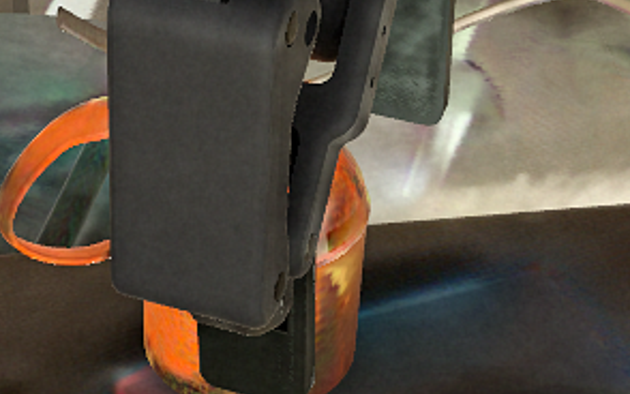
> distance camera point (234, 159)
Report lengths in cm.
Looks like 27.7 centimetres.
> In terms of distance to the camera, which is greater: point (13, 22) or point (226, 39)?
Point (13, 22) is further.
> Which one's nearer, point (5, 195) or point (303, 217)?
Point (303, 217) is closer to the camera.
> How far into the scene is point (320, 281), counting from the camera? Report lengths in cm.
The depth is 55.3 centimetres.
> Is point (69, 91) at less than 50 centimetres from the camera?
No.
